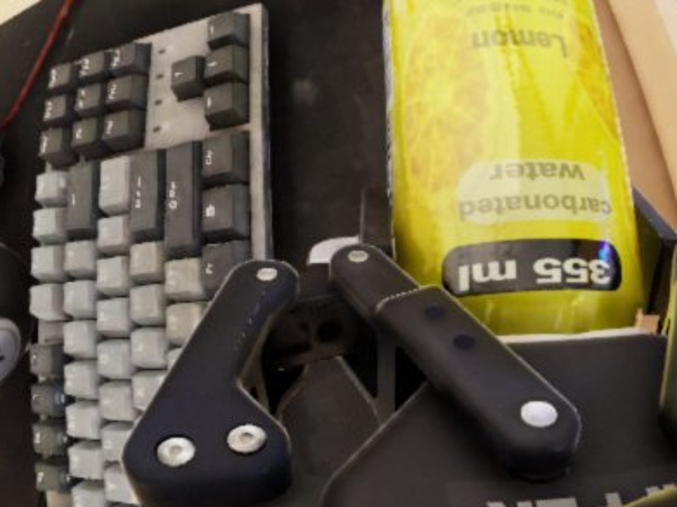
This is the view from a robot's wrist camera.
If I'm looking through this camera, how far away is point (135, 151), in cm? Round it. Say it as you would aloud. Answer: twenty-seven centimetres
quick q: point (393, 128) under 36 centimetres from the cam? Answer yes or no. Answer: yes
How far into the scene is point (274, 141), counting from the camera, in cm? Round it. Say it as you would aloud. Answer: twenty-seven centimetres
Which of these is closer to the viewer: point (511, 11) or point (19, 428)? Answer: point (511, 11)
what is distance of point (161, 168) to the camera
In cm, please. Round it. Say it as you would aloud. Answer: twenty-six centimetres
depth from camera for point (622, 196)
In cm, please. Round it. Say it as you would aloud. Answer: thirteen centimetres
